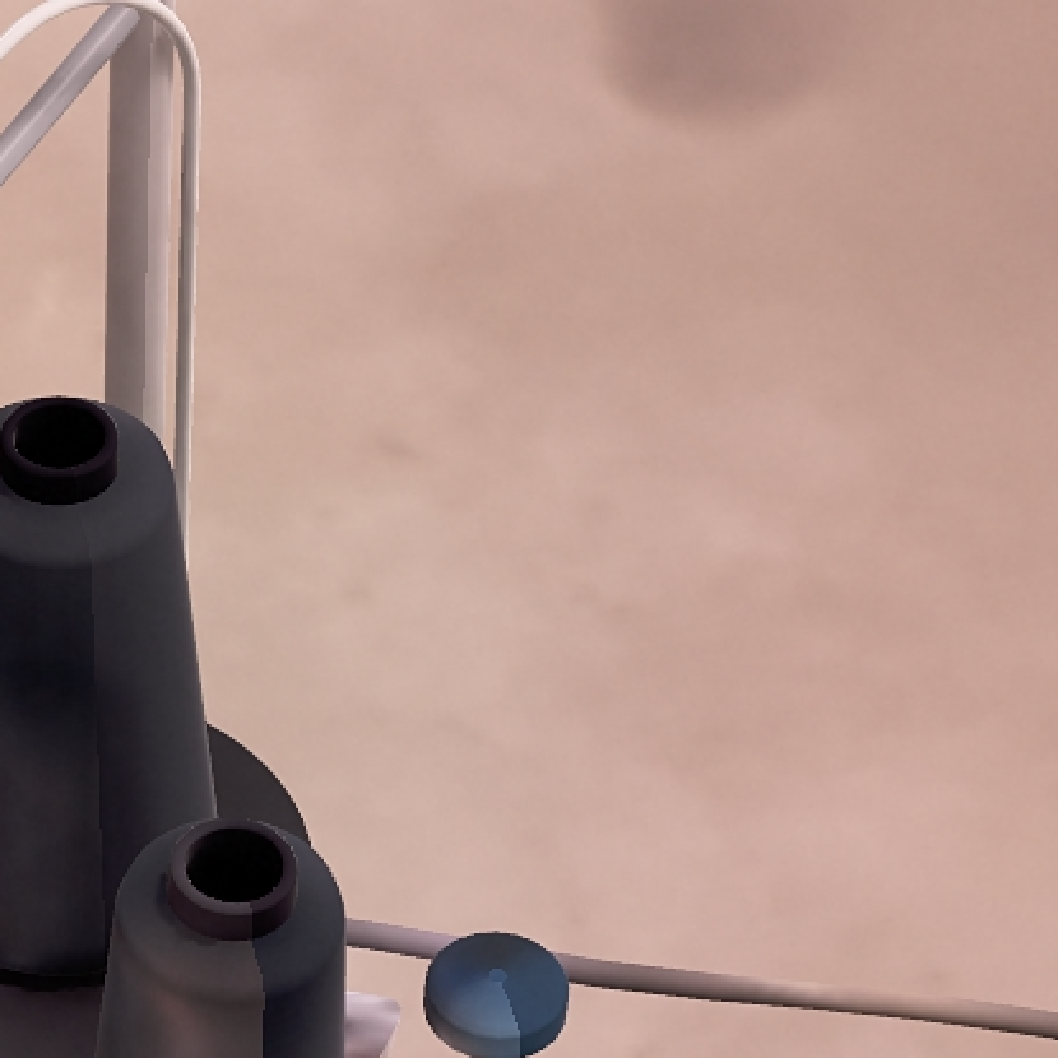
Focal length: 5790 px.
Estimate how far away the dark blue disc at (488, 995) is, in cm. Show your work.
Physical span ≈ 4.0 cm
Edge pixels: (423, 995), (567, 995)
Span in the image = 567 - 423 = 144 px
Depth = focal length · physical span / span in the image = 5790 · 4.0 / 144 = 160.8 cm
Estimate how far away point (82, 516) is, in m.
1.33
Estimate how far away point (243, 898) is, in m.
1.27
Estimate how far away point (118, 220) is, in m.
1.45
